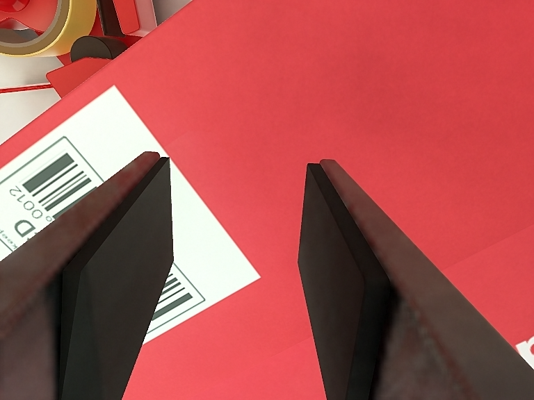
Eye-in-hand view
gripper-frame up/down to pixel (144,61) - up 1.4 inches
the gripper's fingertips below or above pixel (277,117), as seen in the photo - below
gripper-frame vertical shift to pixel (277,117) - up 0.5 inches
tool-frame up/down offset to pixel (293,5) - up 2.2 inches
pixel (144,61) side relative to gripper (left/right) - left
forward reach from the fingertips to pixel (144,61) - 2.9 inches
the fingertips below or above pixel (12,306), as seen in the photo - above
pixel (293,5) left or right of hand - right
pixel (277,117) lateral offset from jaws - right 0.6 inches
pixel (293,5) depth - 5.8 inches
